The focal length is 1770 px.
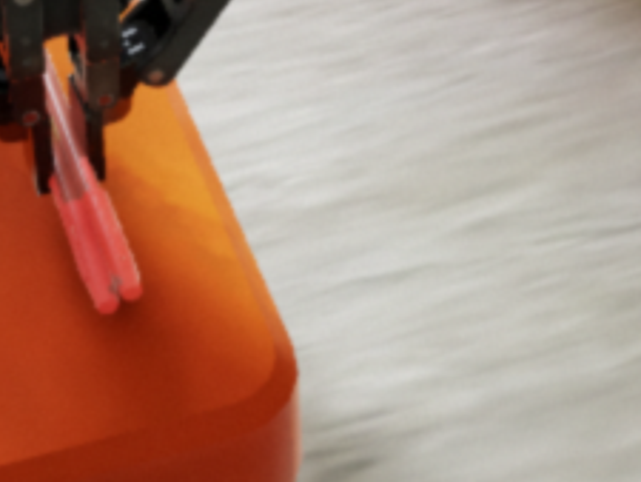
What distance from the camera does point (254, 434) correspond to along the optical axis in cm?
59.5

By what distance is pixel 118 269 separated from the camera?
587 mm

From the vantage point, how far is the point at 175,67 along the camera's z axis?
59.6 cm

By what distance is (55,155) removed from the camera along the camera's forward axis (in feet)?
2.04

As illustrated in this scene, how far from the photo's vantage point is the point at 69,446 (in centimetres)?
57.5

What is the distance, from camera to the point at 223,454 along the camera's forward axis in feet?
1.95

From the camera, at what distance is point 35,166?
0.61m

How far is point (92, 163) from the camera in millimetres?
621

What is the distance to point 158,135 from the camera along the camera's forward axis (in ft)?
2.18
